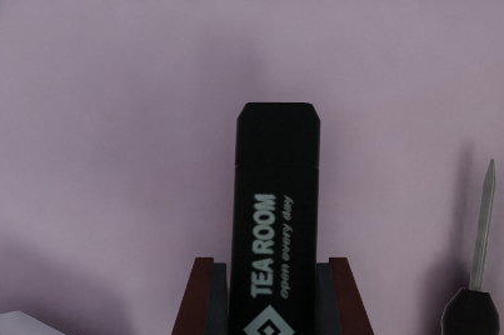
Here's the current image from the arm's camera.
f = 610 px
### To center the gripper on the yellow handled screwdriver at column 467, row 325, go left or right?
Right, no doubt.

### Tell me the up/down offset of the yellow handled screwdriver at column 467, row 325 relative to the end effector's line of sight in the wrist image. Use metres.
0.022 meters down in the wrist view.

### How deep is the yellow handled screwdriver at column 467, row 325 relative to the fingertips, in the gripper's pointing direction? Use metres.
The yellow handled screwdriver at column 467, row 325: 0.018 meters.

